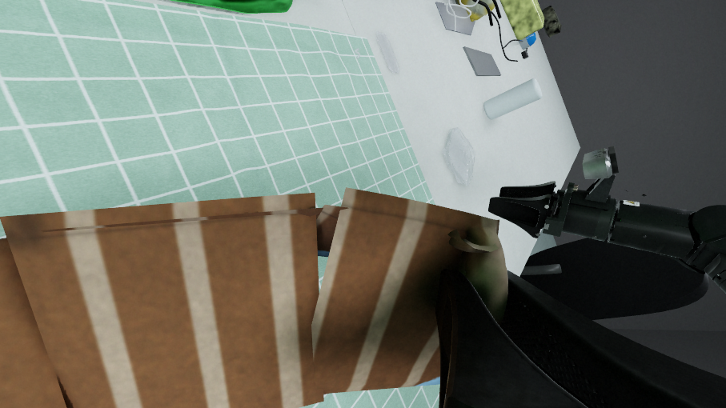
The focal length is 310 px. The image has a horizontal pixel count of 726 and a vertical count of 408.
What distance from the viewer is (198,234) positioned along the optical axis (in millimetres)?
90

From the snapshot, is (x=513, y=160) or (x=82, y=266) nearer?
(x=82, y=266)

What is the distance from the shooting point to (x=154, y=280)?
0.295 feet

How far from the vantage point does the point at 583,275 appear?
45.14 inches

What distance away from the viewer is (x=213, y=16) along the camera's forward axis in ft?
1.196

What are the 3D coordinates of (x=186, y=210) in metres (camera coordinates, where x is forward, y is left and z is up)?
(0.089, 0.052, -0.002)

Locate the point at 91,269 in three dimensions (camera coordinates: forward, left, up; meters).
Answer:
(0.084, 0.077, -0.018)

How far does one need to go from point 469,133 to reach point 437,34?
31.1cm

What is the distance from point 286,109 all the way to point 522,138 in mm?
1211

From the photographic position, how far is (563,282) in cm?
117.9

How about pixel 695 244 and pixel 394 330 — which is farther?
pixel 695 244

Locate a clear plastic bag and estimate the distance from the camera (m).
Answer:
(462,162), 0.744 m

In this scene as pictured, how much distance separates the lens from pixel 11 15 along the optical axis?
0.754ft

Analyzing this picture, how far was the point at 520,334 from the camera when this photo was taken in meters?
0.097

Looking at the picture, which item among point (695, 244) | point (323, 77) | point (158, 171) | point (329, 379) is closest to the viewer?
point (329, 379)

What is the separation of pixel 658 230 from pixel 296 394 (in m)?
0.445

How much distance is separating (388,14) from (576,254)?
1169 mm

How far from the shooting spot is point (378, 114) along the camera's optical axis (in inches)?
22.69
